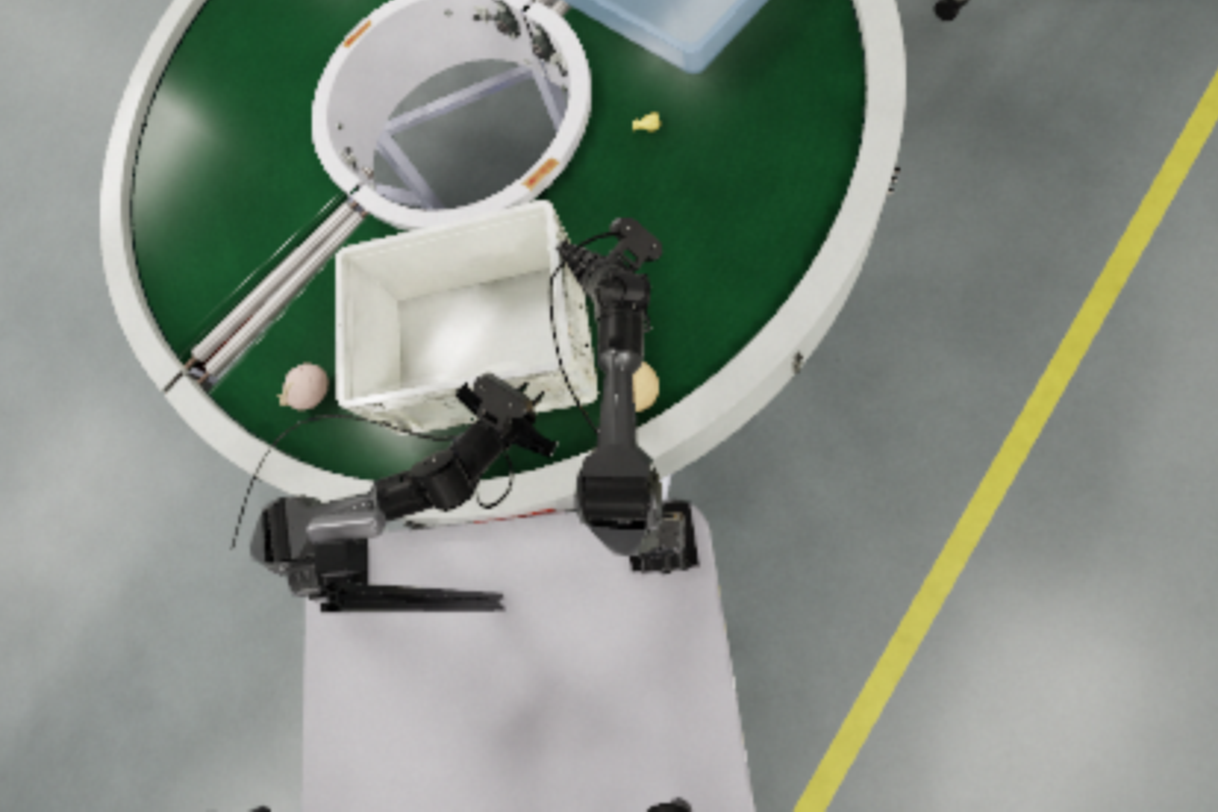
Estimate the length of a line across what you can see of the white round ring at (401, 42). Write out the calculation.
True size ≈ 59.0 cm
Edges: (356, 202), (549, 9)
Size in pixels = √((549 - 356)² + (202 - 9)²) = 273 px
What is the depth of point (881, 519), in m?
1.910
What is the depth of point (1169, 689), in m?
1.645
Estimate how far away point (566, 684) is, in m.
1.268
